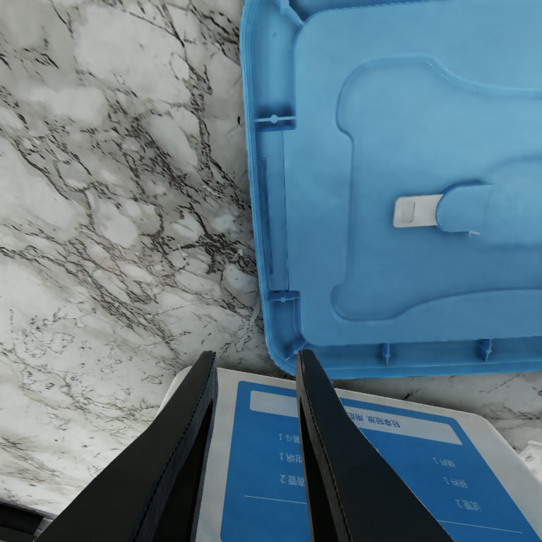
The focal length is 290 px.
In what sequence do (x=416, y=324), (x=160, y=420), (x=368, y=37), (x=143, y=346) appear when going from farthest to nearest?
(x=143, y=346)
(x=416, y=324)
(x=368, y=37)
(x=160, y=420)

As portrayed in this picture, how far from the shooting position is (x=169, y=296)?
212 mm

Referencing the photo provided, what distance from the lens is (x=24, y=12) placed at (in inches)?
5.64

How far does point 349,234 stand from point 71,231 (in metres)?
0.18

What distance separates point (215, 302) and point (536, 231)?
0.21 meters

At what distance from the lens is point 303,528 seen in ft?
0.47

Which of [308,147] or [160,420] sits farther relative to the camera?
[308,147]

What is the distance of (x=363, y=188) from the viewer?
0.17 m

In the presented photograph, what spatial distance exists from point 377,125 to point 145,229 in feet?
0.50

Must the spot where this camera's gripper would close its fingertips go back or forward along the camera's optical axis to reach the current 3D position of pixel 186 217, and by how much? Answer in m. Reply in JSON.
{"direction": "forward", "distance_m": 0.088}

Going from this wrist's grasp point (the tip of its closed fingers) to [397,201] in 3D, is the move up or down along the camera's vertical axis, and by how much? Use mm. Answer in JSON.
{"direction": "up", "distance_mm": 72}

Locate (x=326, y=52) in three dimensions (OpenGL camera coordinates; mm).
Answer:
(27, 106, -142)

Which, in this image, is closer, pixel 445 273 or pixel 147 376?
pixel 445 273

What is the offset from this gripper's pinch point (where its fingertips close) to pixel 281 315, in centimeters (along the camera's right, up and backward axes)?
(1.3, -0.2, -11.6)

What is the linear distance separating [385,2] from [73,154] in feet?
0.60

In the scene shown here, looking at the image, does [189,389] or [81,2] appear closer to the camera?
[189,389]

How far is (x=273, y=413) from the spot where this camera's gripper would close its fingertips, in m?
0.12

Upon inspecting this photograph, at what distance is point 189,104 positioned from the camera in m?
0.16

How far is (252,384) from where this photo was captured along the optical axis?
0.727ft

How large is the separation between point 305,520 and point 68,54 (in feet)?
0.87

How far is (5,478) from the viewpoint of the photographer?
305 millimetres

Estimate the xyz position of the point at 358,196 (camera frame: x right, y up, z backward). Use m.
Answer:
(0.052, 0.044, -0.175)

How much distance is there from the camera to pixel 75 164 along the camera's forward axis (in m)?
0.17

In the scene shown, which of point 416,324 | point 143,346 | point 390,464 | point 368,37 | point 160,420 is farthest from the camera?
point 143,346

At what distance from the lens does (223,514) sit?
140 mm

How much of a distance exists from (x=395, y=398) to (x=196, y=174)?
24.2cm

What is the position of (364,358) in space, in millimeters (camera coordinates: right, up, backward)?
(73, -69, -231)
